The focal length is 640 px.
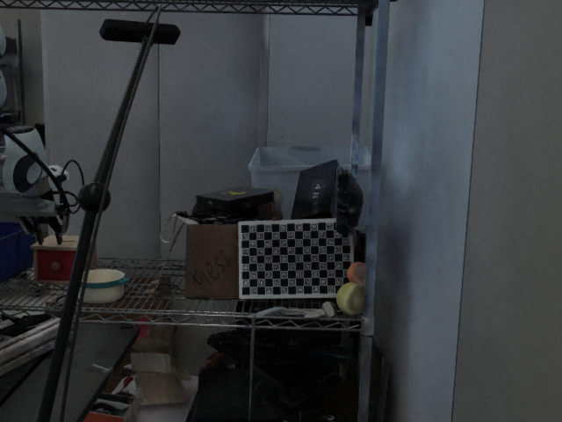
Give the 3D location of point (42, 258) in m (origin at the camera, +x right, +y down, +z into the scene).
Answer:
(-0.677, 0.133, 1.824)

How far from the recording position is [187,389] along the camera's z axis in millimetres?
2139

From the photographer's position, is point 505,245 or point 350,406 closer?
point 505,245

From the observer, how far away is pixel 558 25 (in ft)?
2.495

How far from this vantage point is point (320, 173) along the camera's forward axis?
1894 mm

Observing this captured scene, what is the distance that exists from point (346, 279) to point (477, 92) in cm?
68.7

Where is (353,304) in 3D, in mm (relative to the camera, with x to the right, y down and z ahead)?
(179, 231, 1585)

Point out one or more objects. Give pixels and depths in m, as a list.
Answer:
- black package [229, 198]: 1.786 m
- checkered calibration board [265, 271]: 1.680 m

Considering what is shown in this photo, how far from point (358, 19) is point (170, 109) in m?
1.002

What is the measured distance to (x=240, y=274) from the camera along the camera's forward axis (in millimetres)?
1688

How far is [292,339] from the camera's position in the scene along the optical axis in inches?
71.62

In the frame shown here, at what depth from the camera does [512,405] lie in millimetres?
876

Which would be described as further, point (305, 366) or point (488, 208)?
point (305, 366)

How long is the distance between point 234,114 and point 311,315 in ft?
4.211

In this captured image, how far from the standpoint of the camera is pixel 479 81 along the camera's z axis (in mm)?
1074

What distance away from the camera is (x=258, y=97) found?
2651 mm

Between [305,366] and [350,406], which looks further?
[350,406]

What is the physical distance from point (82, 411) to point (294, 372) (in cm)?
84.7
